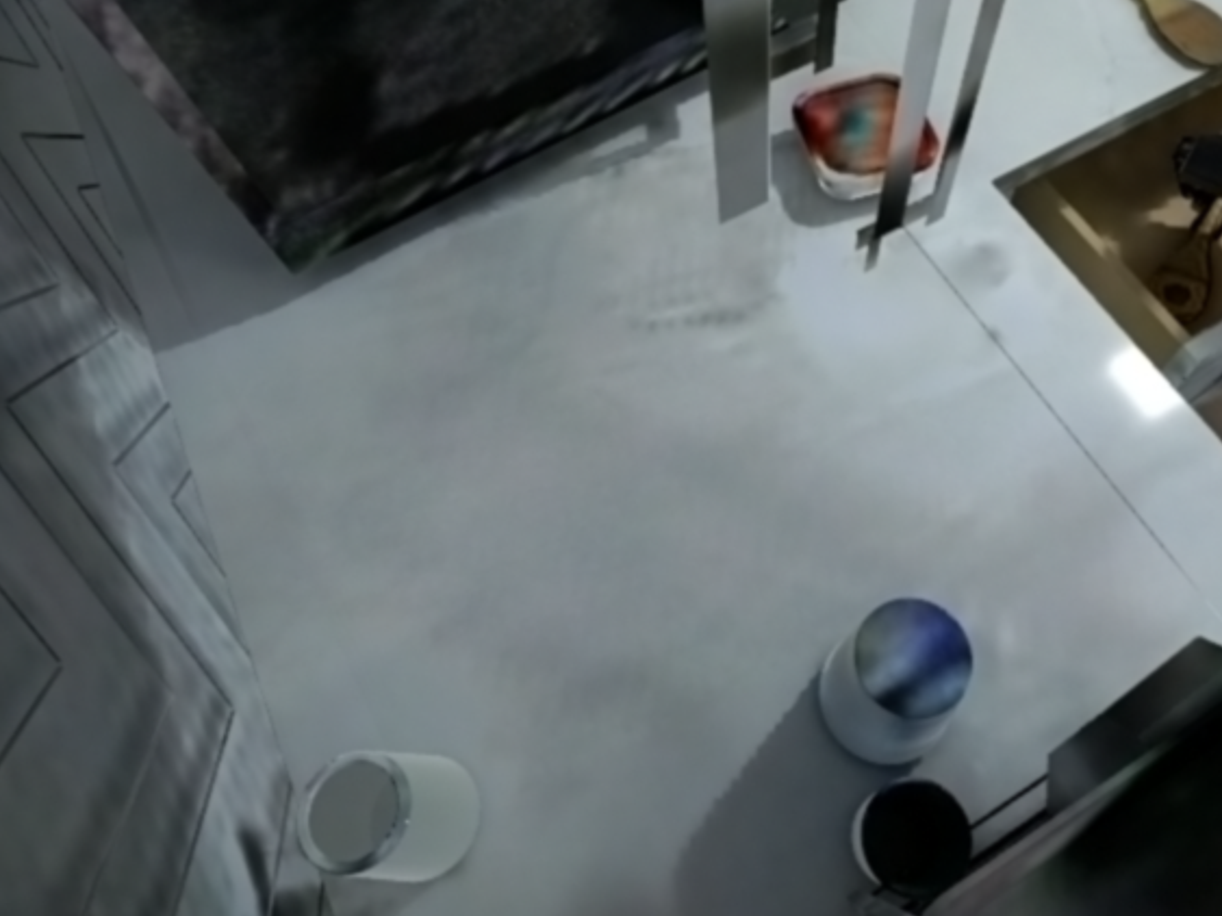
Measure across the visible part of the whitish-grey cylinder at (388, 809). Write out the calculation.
Real size ≈ 6.3 cm
Opposite edges: (382, 879), (393, 753)
Size in the image = √((393 − 382)² + (879 − 753)²) = 126 px
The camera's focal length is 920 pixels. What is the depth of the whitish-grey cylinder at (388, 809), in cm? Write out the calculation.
Distance from the camera = focal length × real size ÷ size in the image = 920 × 6.3 ÷ 126 = 46.0 cm
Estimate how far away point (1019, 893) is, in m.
0.33
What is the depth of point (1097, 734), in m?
0.40
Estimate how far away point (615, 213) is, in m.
0.75
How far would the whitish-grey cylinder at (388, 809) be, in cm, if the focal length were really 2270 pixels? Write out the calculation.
Distance from the camera = focal length × real size ÷ size in the image = 2270 × 6.3 ÷ 126 = 113.5 cm
